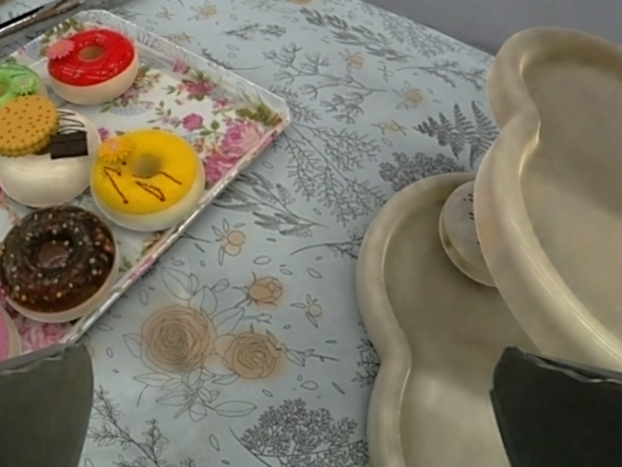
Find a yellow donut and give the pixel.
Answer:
(115, 176)

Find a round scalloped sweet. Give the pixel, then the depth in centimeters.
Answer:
(29, 123), 29.5 centimeters

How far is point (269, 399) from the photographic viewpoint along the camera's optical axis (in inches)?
10.64

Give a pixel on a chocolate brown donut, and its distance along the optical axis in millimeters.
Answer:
(29, 246), 263 millimeters

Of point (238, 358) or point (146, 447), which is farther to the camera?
point (238, 358)

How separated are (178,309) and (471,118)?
0.269 m

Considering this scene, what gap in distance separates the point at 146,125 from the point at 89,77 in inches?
2.08

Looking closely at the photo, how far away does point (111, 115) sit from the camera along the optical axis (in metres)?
0.356

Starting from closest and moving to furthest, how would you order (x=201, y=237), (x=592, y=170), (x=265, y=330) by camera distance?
(x=592, y=170)
(x=265, y=330)
(x=201, y=237)

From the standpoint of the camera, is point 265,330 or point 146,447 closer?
point 146,447

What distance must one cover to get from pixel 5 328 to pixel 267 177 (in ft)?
0.611

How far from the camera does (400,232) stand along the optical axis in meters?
0.336

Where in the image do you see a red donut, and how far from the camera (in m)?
[88, 65], 0.342 m

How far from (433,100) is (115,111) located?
0.243 m

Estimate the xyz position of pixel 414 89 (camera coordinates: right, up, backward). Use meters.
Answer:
(0.084, 0.114, -0.424)

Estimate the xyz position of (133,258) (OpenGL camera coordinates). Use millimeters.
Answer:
(-100, -15, -299)

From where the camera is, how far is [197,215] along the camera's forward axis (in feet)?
1.009

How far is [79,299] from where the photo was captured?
0.256m

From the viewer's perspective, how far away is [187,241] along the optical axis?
0.316 meters

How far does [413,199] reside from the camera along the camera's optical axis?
0.337m

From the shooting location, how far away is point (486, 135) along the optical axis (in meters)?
0.407
